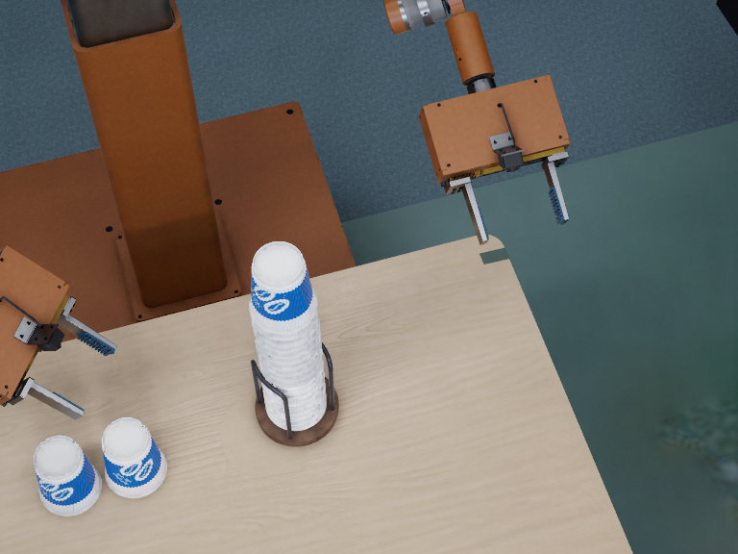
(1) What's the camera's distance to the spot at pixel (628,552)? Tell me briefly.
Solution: About 1.86 metres.
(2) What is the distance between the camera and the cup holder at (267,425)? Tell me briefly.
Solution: Estimated at 1.95 metres.
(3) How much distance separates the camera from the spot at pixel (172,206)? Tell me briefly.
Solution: Somewhere near 2.23 metres.
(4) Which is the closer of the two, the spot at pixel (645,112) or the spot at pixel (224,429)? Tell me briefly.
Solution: Looks like the spot at pixel (224,429).
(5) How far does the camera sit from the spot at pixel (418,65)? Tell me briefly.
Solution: Estimated at 3.05 metres.
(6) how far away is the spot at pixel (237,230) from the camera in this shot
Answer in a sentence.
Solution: That's 2.54 metres.
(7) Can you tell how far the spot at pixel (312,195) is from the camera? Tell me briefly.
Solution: About 2.57 metres.
